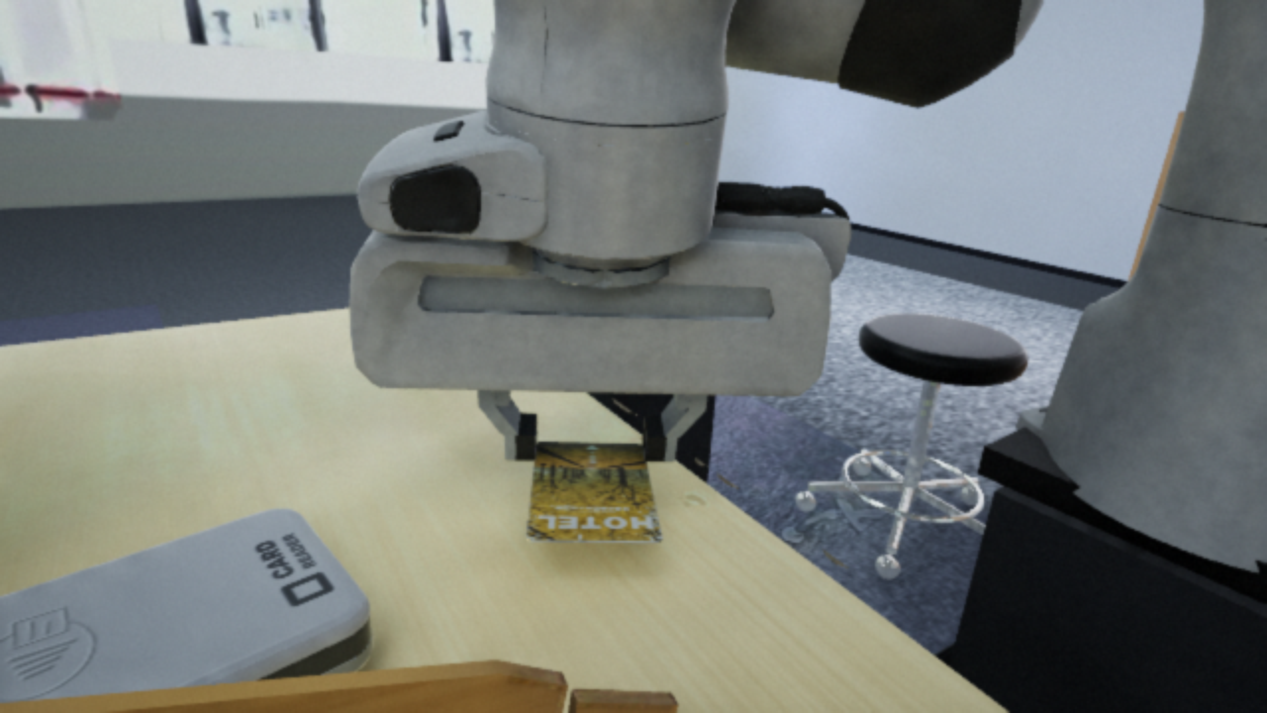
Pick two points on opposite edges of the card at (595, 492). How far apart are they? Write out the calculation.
True span ≈ 5.4 cm
Edge pixels: (530, 492), (652, 492)
Span in pixels = 652 − 530 = 122 px
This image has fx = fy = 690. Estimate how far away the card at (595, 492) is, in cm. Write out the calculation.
Distance from the camera = focal length × true span / span in pixels = 690 × 5.4 / 122 = 30.5 cm
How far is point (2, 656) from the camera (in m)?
0.204
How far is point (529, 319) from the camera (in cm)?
28.0
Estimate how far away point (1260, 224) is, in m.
0.284
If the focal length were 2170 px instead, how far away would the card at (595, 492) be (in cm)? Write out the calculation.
Distance from the camera = focal length × true span / span in pixels = 2170 × 5.4 / 122 = 96.0 cm
